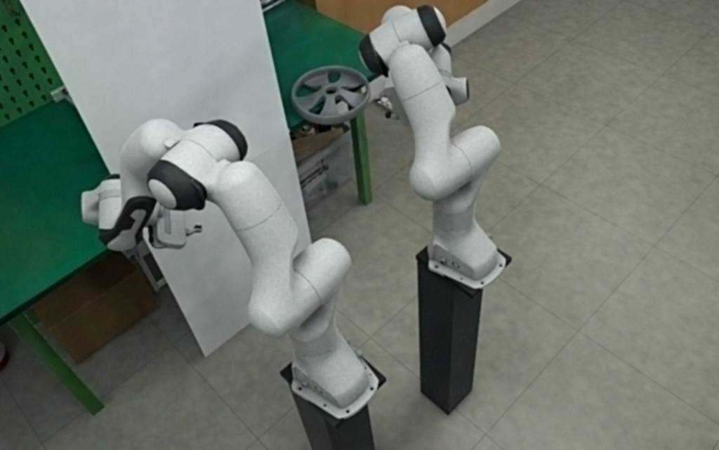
Question: What's the range from the camera to the gray wheel at pixel (319, 84) in metres? Digits only.
Answer: 2.31

Question: What's the distance from my viewpoint to the surface at (611, 272) in metres? Digits only.
Answer: 2.69

Question: What's the as-the-crow-flies distance from the gray wheel at pixel (319, 84) to the surface at (77, 245) in metres? Digits only.
Answer: 1.01

Question: What's the distance from my viewpoint to the surface at (593, 287) in metres? Digits only.
Answer: 2.65

